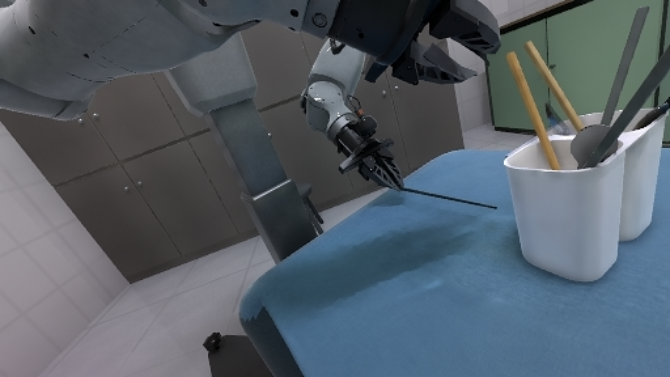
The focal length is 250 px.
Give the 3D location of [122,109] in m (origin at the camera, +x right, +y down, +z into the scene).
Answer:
(-1.316, -0.490, 1.527)

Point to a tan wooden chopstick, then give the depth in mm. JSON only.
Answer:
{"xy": [534, 113], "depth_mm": 265}

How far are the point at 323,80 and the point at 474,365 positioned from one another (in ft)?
1.854

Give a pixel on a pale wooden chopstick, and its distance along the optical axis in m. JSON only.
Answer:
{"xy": [556, 90], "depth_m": 0.289}

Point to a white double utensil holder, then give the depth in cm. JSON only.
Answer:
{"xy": [614, 207], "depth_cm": 22.1}

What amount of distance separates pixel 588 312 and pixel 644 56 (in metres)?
1.661

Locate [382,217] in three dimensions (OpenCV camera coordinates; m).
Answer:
(0.094, 0.058, 0.484)

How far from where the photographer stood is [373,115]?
1.743 metres

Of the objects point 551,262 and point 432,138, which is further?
point 432,138

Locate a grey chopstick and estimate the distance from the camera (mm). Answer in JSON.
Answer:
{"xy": [641, 13], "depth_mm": 203}

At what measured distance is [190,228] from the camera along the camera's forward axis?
181.3 centimetres

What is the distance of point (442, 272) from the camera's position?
312mm

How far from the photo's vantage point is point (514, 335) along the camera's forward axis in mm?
221

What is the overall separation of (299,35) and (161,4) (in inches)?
61.58

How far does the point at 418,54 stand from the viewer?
258 millimetres

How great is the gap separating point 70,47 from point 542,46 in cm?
217.9

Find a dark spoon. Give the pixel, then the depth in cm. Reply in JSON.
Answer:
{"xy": [657, 111], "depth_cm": 23.0}

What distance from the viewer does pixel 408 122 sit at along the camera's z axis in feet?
5.875

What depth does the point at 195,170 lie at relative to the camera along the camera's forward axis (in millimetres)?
1695

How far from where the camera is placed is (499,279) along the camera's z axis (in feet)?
0.909

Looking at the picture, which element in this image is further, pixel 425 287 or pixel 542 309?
pixel 425 287

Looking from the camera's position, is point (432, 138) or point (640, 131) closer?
point (640, 131)
